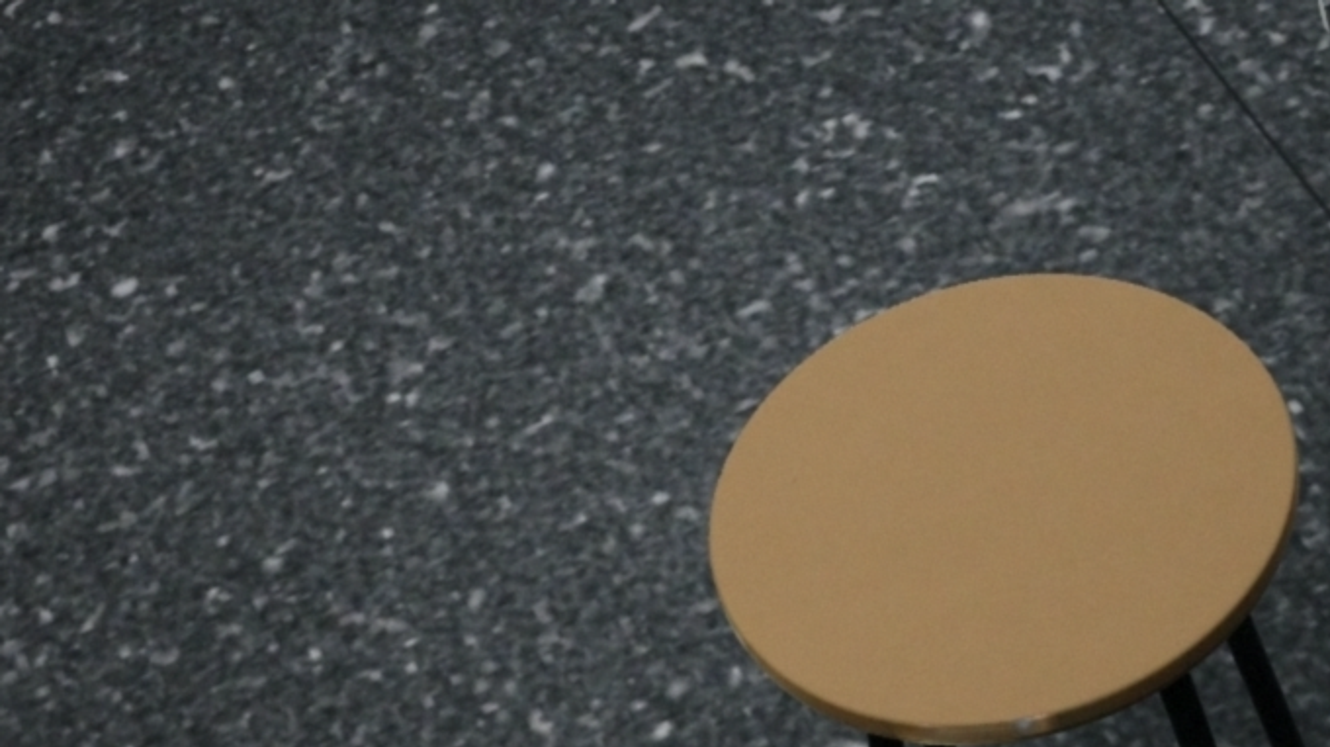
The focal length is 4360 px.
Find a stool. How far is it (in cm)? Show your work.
Position in the image: (1078, 515)
Endpoints: (716, 587), (1284, 549)
Apparent span = √((1284 − 716)² + (587 − 549)²) = 569 px
True span ≈ 31.4 cm
Depth = focal length × true span / apparent span = 4360 × 31.4 / 569 = 240.6 cm
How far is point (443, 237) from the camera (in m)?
3.31
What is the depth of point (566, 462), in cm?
312.3
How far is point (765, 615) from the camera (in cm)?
238.2
